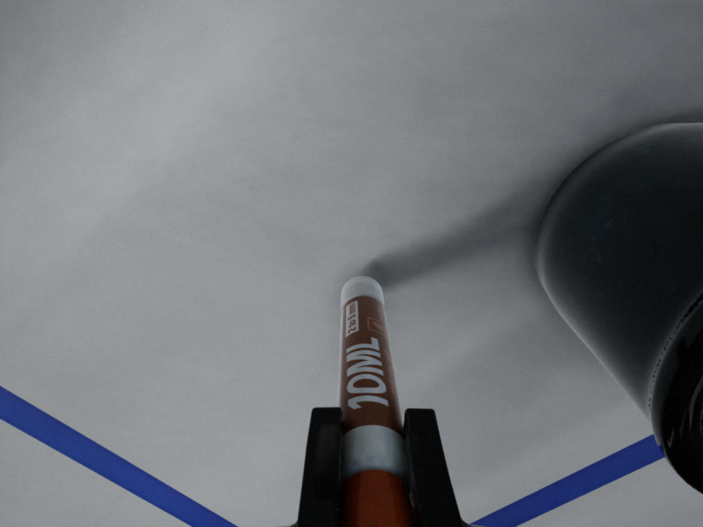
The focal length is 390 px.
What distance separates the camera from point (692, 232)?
0.101 metres

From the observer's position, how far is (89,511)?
0.262m

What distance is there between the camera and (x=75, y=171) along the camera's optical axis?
16.3 cm

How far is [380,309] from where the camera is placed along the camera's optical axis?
14.6cm

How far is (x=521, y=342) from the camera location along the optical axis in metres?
0.201

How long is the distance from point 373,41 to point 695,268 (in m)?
0.121

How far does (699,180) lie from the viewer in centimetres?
10.9

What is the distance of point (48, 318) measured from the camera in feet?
0.639

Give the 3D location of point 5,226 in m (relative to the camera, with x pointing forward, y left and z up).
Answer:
(0.173, 0.152, 0.016)

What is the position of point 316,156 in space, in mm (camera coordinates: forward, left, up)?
(160, 14, 44)

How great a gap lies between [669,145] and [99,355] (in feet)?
0.860

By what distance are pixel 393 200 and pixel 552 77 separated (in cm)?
7.5

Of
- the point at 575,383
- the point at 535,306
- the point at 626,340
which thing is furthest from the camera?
the point at 575,383

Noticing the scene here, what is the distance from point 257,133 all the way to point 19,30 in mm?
89

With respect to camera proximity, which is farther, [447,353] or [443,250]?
[447,353]

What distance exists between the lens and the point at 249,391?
0.708 feet

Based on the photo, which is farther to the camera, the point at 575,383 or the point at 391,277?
the point at 575,383
